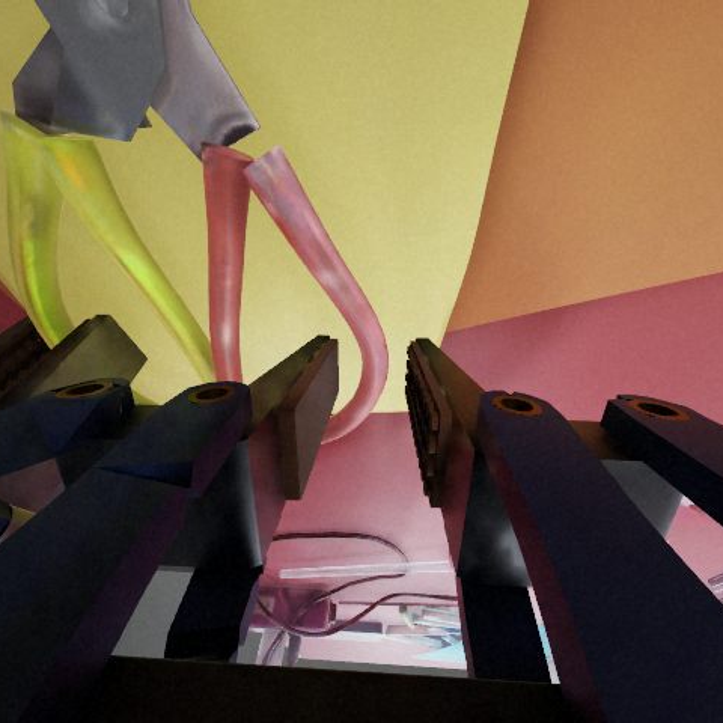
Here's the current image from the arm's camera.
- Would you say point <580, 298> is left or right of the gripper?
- Right.
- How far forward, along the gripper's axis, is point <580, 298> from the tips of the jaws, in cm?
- 0.9 cm.
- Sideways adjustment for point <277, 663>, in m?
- Left 0.105 m.
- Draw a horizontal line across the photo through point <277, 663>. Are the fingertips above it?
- Yes.
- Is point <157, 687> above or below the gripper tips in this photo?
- Below.
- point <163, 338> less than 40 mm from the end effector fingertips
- No.
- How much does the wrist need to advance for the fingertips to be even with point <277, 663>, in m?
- 0.102 m.
